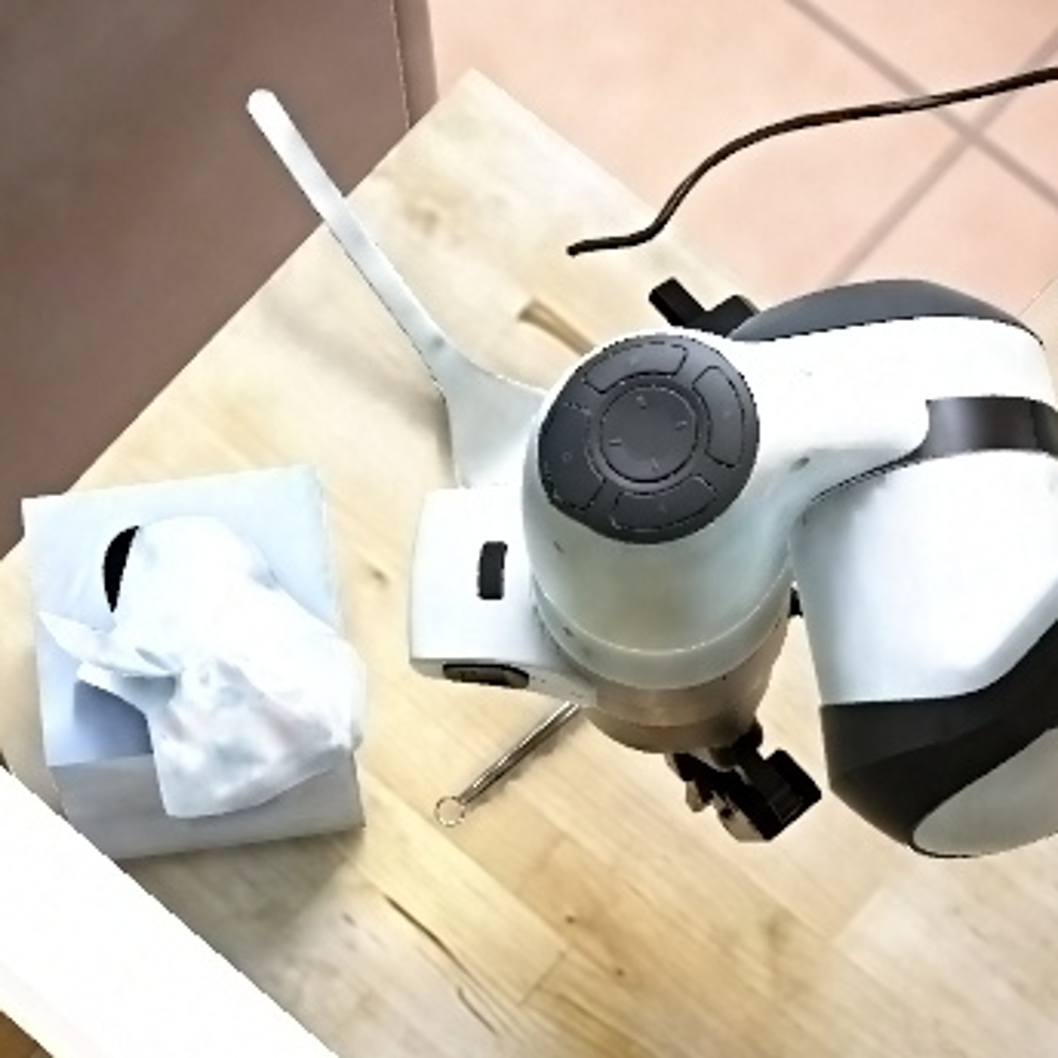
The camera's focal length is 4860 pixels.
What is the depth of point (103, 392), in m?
2.608
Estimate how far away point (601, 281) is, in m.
2.017
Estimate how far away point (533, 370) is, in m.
2.006
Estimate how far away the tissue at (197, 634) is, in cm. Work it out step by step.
Actual span ≈ 11.4 cm
Opposite edges: (135, 537), (294, 783)
Span in the image = √((294 − 135)² + (783 − 537)²) = 293 px
Distance from the camera = focal length × actual span / span in the image = 4860 × 11.4 / 293 = 189.1 cm
